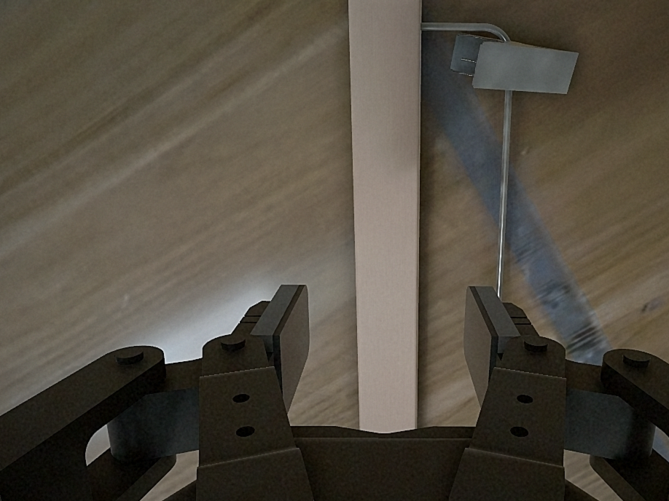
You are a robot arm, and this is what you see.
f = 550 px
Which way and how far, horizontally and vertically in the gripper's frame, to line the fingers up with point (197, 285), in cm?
left by 8.8 centimetres, then down by 2.3 centimetres

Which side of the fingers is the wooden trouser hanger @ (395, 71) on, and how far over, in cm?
right by 0.3 centimetres

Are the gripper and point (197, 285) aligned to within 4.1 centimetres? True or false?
false

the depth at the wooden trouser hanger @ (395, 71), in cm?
21.1 centimetres

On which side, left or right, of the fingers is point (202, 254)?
left

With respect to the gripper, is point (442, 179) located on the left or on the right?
right

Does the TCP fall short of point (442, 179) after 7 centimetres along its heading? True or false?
true

